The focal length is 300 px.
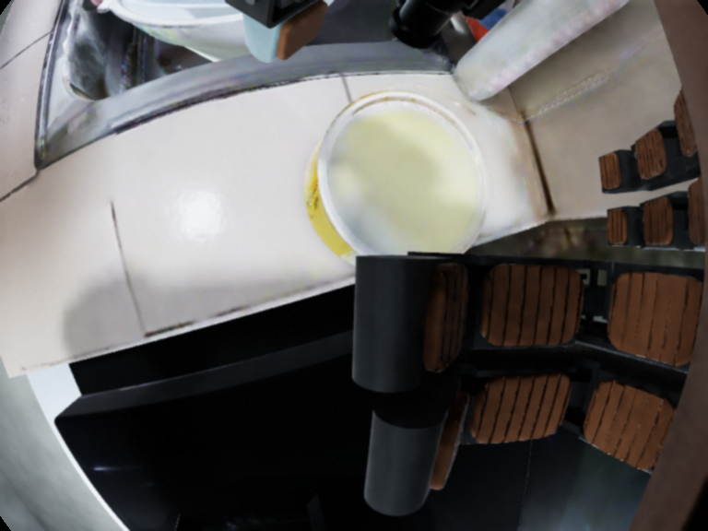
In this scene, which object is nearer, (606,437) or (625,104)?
(606,437)

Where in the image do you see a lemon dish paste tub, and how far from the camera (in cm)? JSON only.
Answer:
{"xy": [404, 144], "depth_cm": 17.0}

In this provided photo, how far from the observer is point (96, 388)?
9.63 inches

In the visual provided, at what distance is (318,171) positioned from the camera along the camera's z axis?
15.4cm

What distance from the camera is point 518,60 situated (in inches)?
6.41

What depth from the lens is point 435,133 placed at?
0.175 metres

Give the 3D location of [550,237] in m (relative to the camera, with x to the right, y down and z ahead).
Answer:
(0.225, -0.032, 0.290)

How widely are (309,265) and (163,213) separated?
113mm

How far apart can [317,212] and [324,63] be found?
12.5cm

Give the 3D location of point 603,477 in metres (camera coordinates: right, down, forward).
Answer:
(0.289, 0.246, 0.195)

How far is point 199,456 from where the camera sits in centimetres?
21.8

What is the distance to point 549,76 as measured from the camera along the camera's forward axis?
196mm

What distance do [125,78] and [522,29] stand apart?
1.437 ft

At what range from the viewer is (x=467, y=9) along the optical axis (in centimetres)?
15.5

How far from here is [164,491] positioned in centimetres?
20.7

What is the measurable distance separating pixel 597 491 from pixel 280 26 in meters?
0.484

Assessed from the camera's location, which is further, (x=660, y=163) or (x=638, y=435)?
(x=660, y=163)
